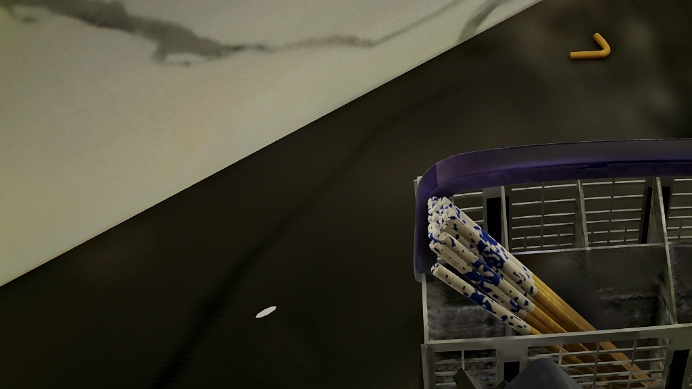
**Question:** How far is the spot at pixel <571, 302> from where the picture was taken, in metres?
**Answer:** 1.2

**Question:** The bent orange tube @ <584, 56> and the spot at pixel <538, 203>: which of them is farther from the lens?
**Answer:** bent orange tube @ <584, 56>

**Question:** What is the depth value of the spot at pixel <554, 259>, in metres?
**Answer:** 1.2

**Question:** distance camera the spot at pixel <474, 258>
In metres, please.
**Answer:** 1.1

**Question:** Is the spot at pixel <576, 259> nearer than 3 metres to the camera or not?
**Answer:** Yes.

